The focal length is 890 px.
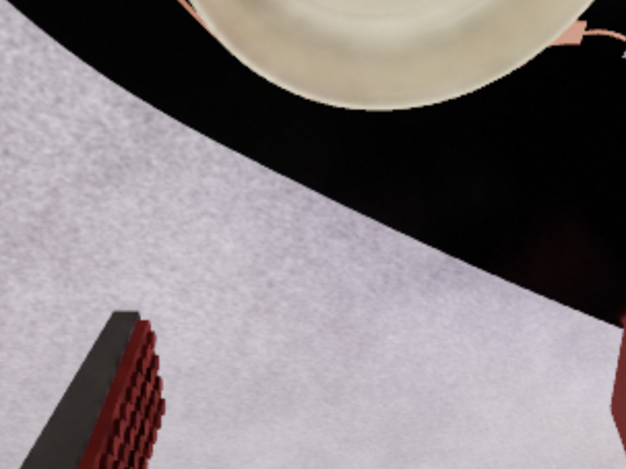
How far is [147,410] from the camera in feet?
0.517

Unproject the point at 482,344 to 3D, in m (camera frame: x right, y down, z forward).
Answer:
(0.227, 0.147, 1.181)

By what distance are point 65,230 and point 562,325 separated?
0.676 metres

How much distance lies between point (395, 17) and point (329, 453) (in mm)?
943

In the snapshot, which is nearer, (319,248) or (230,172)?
(230,172)

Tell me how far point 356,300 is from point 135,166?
1.084 ft

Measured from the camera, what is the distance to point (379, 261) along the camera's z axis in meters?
1.031

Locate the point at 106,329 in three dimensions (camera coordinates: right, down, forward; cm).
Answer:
(-3.6, 1.6, 15.7)

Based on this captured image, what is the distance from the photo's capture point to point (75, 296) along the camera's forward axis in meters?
0.947

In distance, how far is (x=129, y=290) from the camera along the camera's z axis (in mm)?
960

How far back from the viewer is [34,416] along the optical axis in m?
1.044

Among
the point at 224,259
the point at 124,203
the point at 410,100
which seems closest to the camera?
the point at 410,100

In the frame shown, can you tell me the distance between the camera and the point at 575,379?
1294 mm

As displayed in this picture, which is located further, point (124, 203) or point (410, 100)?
point (124, 203)

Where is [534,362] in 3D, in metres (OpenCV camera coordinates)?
(0.312, 0.181, 1.240)

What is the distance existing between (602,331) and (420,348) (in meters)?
0.283

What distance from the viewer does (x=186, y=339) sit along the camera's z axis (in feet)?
3.379

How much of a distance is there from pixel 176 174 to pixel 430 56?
1.703 ft

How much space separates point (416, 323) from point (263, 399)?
0.216m

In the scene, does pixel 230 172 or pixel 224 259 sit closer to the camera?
pixel 230 172

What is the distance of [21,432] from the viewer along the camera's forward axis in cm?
105.6

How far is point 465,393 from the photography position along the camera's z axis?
1.243 meters

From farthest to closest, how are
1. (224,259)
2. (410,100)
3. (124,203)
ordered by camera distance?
(224,259) > (124,203) > (410,100)
